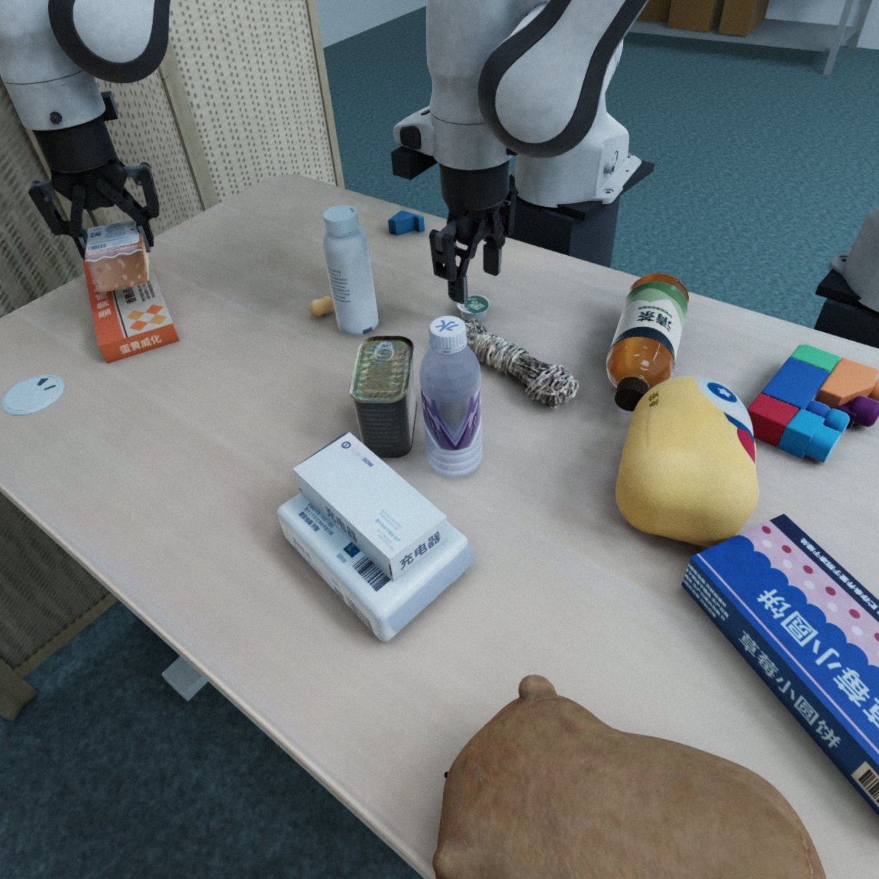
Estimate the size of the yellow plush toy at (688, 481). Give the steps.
Real size ≈ 14.8 cm
Endpoints: (675, 539), (713, 380)
Size in pixels = √((713 - 675)² + (539 - 380)²) = 163 px
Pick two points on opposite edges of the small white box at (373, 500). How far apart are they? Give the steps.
Real size ≈ 6.7 cm
Endpoints: (342, 533), (398, 475)
Size in pixels = √((398 - 342)² + (533 - 475)²) = 81 px
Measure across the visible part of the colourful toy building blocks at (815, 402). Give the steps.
Real size ≈ 8.4 cm
Endpoints: (777, 371), (847, 429)
Size in pixels = √((847 - 777)² + (429 - 371)²) = 91 px
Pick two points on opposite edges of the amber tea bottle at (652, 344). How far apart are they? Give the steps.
Real size ≈ 6.7 cm
Endpoints: (615, 332), (677, 352)
Size in pixels = √((677 - 615)² + (352 - 332)²) = 65 px
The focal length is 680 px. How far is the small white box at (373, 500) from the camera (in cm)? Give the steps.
Depth = focal length × real size / size in pixels = 680 × 6.7 / 81 = 56.2 cm
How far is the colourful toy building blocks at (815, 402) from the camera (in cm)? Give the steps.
Depth = focal length × real size / size in pixels = 680 × 8.4 / 91 = 62.8 cm
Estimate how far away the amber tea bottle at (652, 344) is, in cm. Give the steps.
Depth = focal length × real size / size in pixels = 680 × 6.7 / 65 = 70.1 cm
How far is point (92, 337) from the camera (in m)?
0.889
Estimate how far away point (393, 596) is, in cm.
52.5
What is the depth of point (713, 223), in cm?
241.3
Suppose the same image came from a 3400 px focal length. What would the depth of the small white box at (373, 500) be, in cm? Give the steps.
Depth = focal length × real size / size in pixels = 3400 × 6.7 / 81 = 281.2 cm
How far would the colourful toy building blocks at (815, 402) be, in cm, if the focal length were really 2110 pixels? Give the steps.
Depth = focal length × real size / size in pixels = 2110 × 8.4 / 91 = 194.8 cm
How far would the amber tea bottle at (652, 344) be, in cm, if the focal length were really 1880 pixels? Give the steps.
Depth = focal length × real size / size in pixels = 1880 × 6.7 / 65 = 193.8 cm
